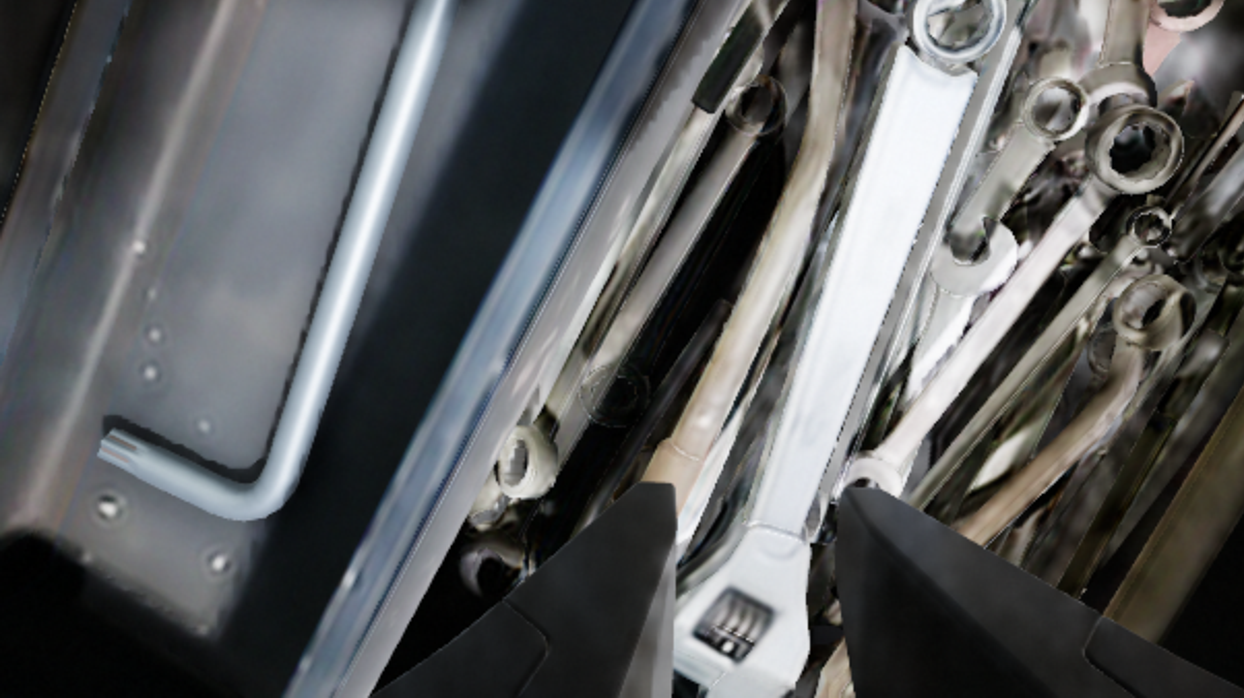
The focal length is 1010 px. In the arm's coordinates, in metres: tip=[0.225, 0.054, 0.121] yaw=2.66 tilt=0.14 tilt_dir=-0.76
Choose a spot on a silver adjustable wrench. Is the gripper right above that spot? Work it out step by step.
Silver adjustable wrench: pixel (879, 221)
Spot straight below the gripper: (781, 245)
Error right in the image ≈ 0.024 m
Error up in the image ≈ 0.009 m
Image right, in the arm's axes = (cos(yaw), sin(yaw)) = (cos(2.66), sin(2.66)) = (-0.886, 0.463)
Image up, in the arm's axes = (-sin(yaw), cos(yaw)) = (-0.463, -0.886)
Move = error right × image right + error up × image up = 0.024 × (-0.886, 0.463) + 0.009 × (-0.463, -0.886) = (-0.025, 0.003) m
Target = tip + move = (0.225, 0.054) + (-0.025, 0.003) = (0.200, 0.057) m
Distance to move = √((-0.025)² + 0.003²) = 0.025 m
Lined up (within 0.02 m)? 0.025 ≥ 0.02, so no
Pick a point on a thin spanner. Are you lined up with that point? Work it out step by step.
Thin spanner: pixel (992, 407)
Spot straight below the gripper: (781, 245)
Error right in the image ≈ 0.063 m
Error up in the image ≈ -0.046 m
Image right, in the arm's axes = (cos(yaw), sin(yaw)) = (cos(2.66), sin(2.66)) = (-0.886, 0.463)
Image up, in the arm's axes = (-sin(yaw), cos(yaw)) = (-0.463, -0.886)
Move = error right × image right + error up × image up = 0.063 × (-0.886, 0.463) + (-0.046) × (-0.463, -0.886) = (-0.035, 0.070) m
Target = tip + move = (0.225, 0.054) + (-0.035, 0.070) = (0.190, 0.124) m
Distance to move = √((-0.035)² + 0.070²) = 0.078 m
Lined up (within 0.02 m)? 0.078 ≥ 0.02, so no
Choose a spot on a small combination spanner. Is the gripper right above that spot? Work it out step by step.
Small combination spanner: pixel (957, 364)
Spot straight below the gripper: (781, 245)
Error right in the image ≈ 0.051 m
Error up in the image ≈ -0.033 m
Image right, in the arm's axes = (cos(yaw), sin(yaw)) = (cos(2.66), sin(2.66)) = (-0.886, 0.463)
Image up, in the arm's axes = (-sin(yaw), cos(yaw)) = (-0.463, -0.886)
Move = error right × image right + error up × image up = 0.051 × (-0.886, 0.463) + (-0.033) × (-0.463, -0.886) = (-0.030, 0.053) m
Target = tip + move = (0.225, 0.054) + (-0.030, 0.053) = (0.195, 0.107) m
Distance to move = √((-0.030)² + 0.053²) = 0.061 m
Lined up (within 0.02 m)? 0.061 ≥ 0.02, so no
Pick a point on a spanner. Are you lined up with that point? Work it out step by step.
Spanner: pixel (848, 71)
Spot straight below the gripper: (781, 245)
Error right in the image ≈ 0.014 m
Error up in the image ≈ 0.046 m
Image right, in the arm's axes = (cos(yaw), sin(yaw)) = (cos(2.66), sin(2.66)) = (-0.886, 0.463)
Image up, in the arm's axes = (-sin(yaw), cos(yaw)) = (-0.463, -0.886)
Move = error right × image right + error up × image up = 0.014 × (-0.886, 0.463) + 0.046 × (-0.463, -0.886) = (-0.034, -0.034) m
Target = tip + move = (0.225, 0.054) + (-0.034, -0.034) = (0.191, 0.020) m
Distance to move = √((-0.034)² + (-0.034)²) = 0.048 m
Lined up (within 0.02 m)? 0.048 ≥ 0.02, so no
